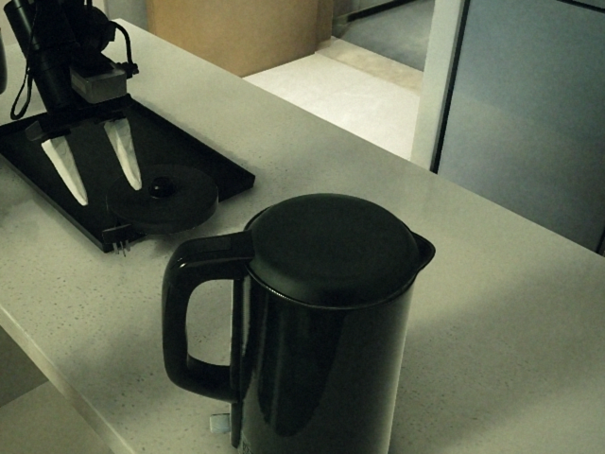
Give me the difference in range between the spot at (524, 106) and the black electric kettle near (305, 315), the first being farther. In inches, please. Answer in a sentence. The difference in camera distance, the spot at (524, 106) minus the black electric kettle near (305, 315), is 68.2 inches.
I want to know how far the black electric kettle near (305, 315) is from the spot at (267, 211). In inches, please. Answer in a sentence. The straight-line distance between the black electric kettle near (305, 315) and the spot at (267, 211) is 3.9 inches.
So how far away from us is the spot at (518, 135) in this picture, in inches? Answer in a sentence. The spot at (518, 135) is at a depth of 88.6 inches.
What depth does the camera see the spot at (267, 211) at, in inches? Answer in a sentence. The spot at (267, 211) appears at a camera distance of 20.5 inches.
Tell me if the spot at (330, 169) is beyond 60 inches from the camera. No.
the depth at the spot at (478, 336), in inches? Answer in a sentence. The depth of the spot at (478, 336) is 29.6 inches.
